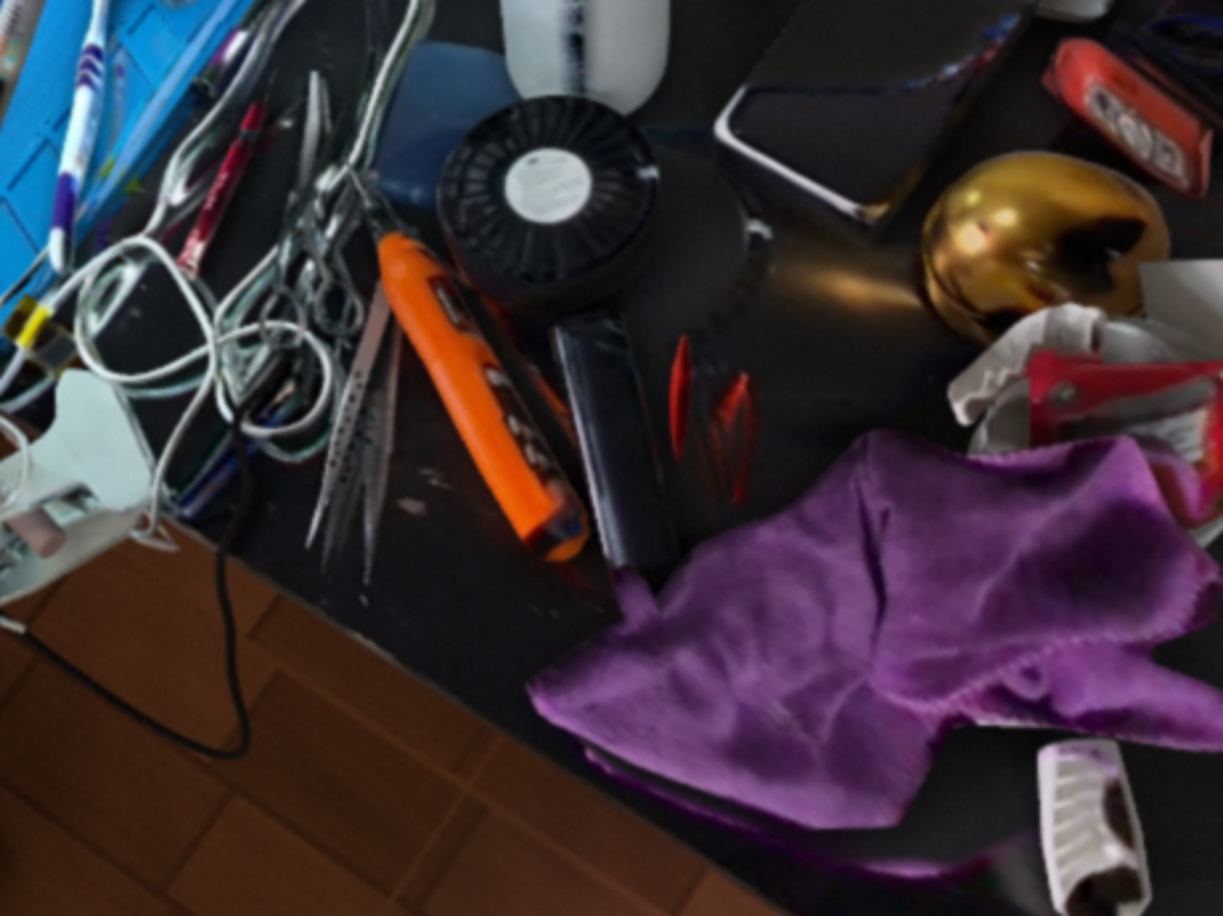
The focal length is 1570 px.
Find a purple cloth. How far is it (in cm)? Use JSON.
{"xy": [938, 620], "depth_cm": 59.0}
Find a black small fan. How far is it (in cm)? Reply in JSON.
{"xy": [596, 181], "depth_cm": 66.3}
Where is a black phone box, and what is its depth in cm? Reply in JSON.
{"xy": [896, 86], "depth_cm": 67.1}
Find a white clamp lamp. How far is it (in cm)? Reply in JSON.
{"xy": [33, 546], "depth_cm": 69.0}
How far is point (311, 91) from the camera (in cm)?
72.8
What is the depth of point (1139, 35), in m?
0.668
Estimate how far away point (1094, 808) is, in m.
0.561
